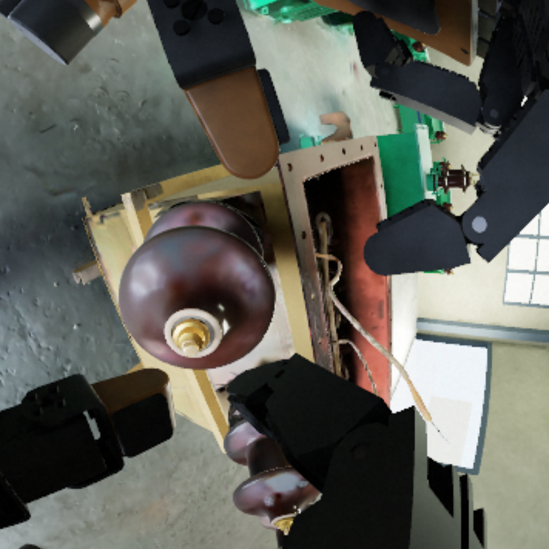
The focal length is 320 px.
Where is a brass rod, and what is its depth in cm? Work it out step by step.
Pixel: (190, 332)
Edges: (173, 332), (209, 335)
Apparent size = sqrt((209 - 173)**2 + (335 - 332)**2) = 36 px
Physical size ~ 2.6 cm
Depth = focal length * physical size / apparent size = 320 * 2.6 / 36 = 23.1 cm
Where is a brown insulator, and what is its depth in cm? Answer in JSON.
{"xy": [158, 287], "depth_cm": 23.8}
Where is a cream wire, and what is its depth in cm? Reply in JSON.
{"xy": [387, 353], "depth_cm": 25.5}
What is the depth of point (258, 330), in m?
0.272
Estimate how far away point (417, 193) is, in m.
1.498
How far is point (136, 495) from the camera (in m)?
1.110
